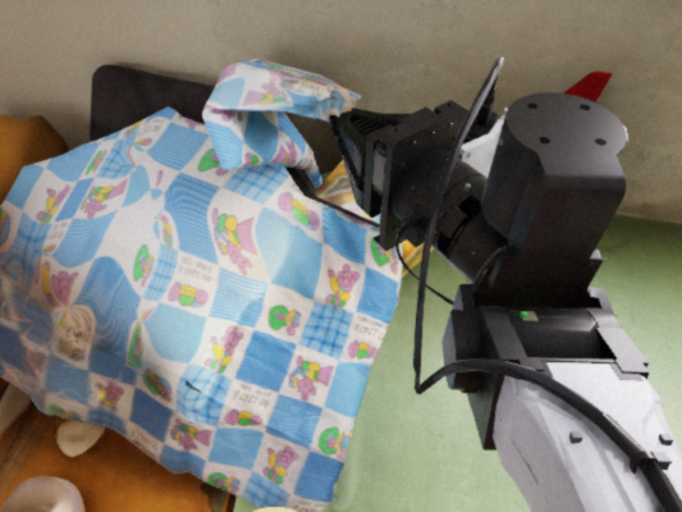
- What's the depth of the surface at column 225, row 506 in this frame?
- Depth: 19.4 inches.
- Depth of the surface at column 279, row 481 from the viewer?
- 18.1 inches, roughly.
- What is the depth value of the surface at column 412, row 484?
- Roughly 19.3 inches from the viewpoint.
- What's the range from the camera to the surface at column 550, row 374?
- Looks like 9.5 inches.
